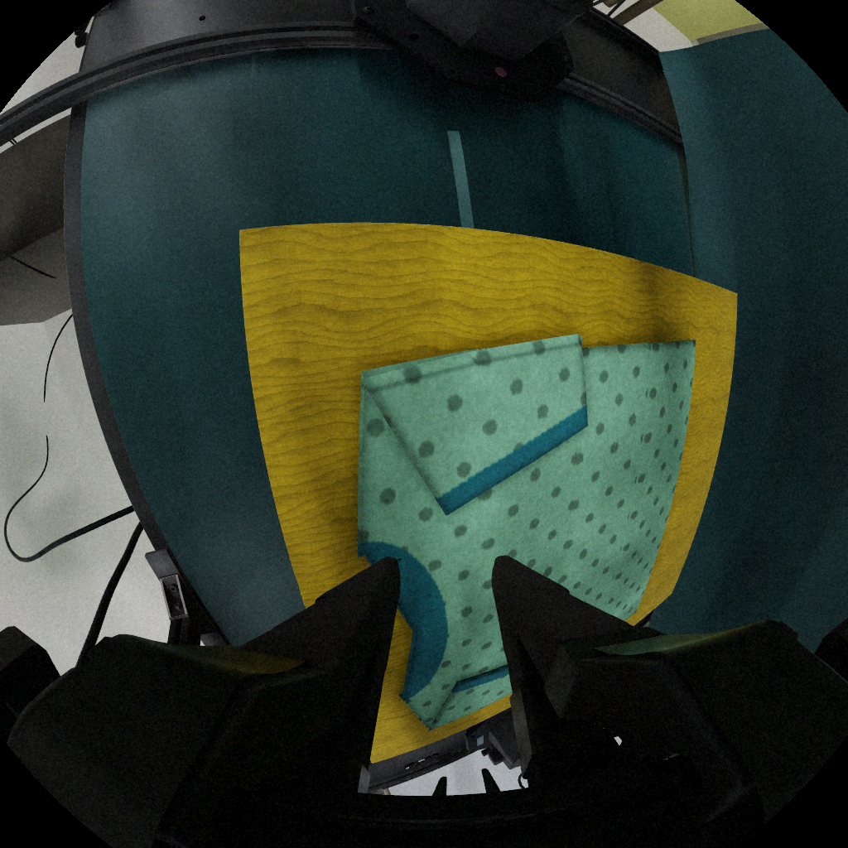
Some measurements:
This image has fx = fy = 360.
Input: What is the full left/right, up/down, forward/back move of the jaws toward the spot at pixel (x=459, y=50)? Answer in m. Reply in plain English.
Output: 0.019 m right, 0.312 m up and 0.101 m forward to reach the spot at pixel (x=459, y=50).
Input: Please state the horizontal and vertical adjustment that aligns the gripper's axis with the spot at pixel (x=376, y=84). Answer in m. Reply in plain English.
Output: 0.043 m left and 0.296 m up should do it.
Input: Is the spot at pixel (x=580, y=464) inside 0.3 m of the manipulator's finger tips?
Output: Yes.
